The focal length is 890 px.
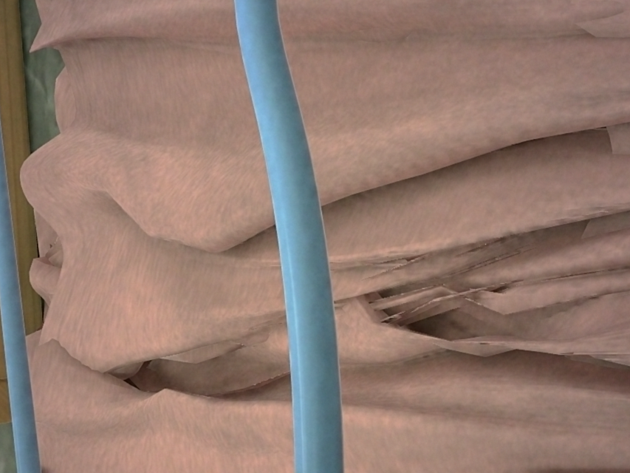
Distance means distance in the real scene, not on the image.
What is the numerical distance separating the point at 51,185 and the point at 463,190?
11.7cm

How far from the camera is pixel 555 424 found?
5.96 inches

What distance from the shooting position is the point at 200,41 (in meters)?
0.226

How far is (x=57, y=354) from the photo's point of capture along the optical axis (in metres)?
0.230

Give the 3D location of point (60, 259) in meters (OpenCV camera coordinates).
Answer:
(-0.073, 0.007, 0.257)

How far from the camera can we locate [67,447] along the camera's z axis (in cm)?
23.4

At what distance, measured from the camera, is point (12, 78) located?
290mm

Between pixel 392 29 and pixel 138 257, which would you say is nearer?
pixel 392 29

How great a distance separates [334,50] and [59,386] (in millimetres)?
109

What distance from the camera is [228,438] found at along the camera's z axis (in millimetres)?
197

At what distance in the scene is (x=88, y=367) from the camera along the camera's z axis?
0.227 meters

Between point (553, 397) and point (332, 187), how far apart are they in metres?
0.060

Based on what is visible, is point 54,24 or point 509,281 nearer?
point 509,281

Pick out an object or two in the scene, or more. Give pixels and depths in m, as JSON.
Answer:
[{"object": "blue hanger", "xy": [320, 372], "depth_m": 0.067}]

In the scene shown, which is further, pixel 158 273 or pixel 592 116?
pixel 158 273

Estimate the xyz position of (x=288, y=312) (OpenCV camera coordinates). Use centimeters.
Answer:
(-0.2, 0.6, 6.9)

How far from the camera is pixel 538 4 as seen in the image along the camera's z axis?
0.536 ft

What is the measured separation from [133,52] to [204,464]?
108 mm
